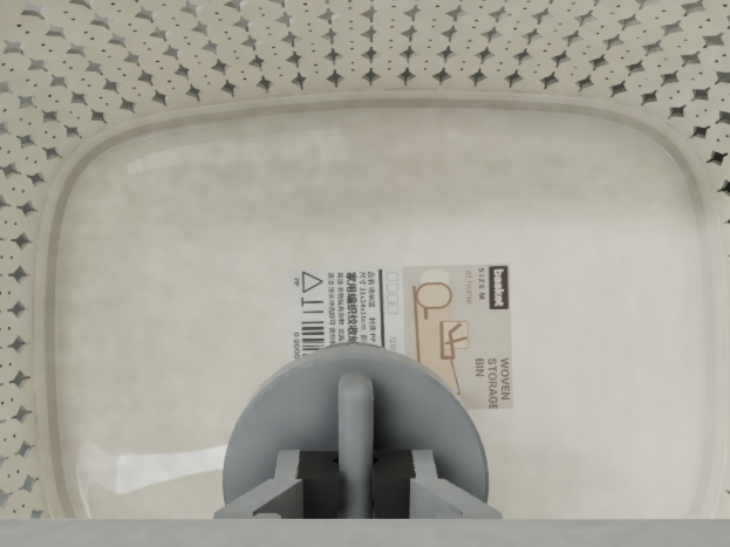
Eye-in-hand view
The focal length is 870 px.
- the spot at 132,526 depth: 0.158 meters.
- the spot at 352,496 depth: 0.201 meters.
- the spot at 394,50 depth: 0.283 meters.
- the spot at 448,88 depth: 0.310 meters.
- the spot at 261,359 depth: 0.315 meters.
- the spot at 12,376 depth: 0.301 meters.
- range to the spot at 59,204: 0.316 meters.
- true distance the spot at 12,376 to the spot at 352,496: 0.157 meters.
